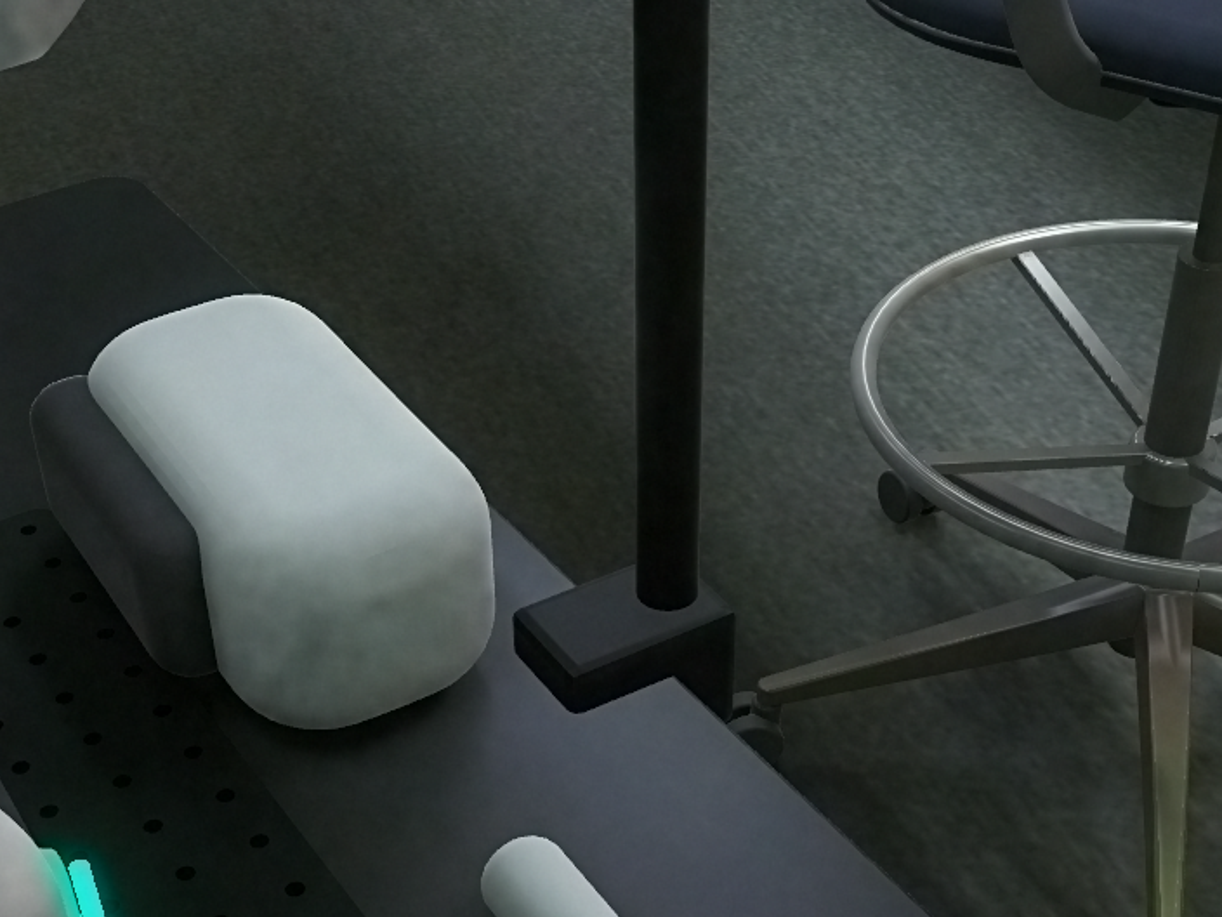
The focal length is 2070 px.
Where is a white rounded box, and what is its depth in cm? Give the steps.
Pixel: (245, 414)
Opposite edges: (126, 618), (418, 418)
Span in pixels = √((418 − 126)² + (618 − 418)²) = 354 px
True span ≈ 11.8 cm
Distance = focal length × true span ÷ span in pixels = 2070 × 11.8 ÷ 354 = 69.0 cm
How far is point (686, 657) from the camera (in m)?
0.72
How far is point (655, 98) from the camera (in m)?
0.60
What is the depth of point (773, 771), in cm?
68.0
